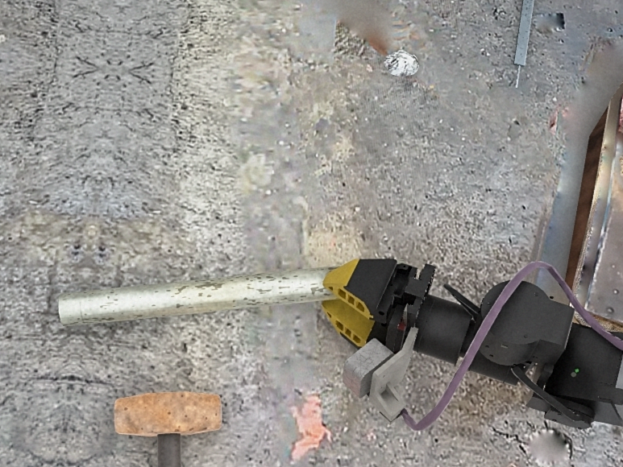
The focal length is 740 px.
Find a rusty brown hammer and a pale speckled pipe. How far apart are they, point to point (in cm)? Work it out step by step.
Rusty brown hammer: pixel (165, 408), depth ≈ 70.6 cm
Pale speckled pipe: pixel (111, 311), depth ≈ 73.9 cm
Gap across the image ≈ 10.8 cm
Depth gap = 73.9 − 70.6 = 3.3 cm
Total distance = √(gap across the image² + depth gap²) = √(10.8² + 3.3²) = 11.3 cm
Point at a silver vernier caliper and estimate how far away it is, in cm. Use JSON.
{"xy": [520, 52], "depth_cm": 89.0}
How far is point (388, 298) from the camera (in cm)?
69.1
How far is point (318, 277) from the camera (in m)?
0.739
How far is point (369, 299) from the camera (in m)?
0.685
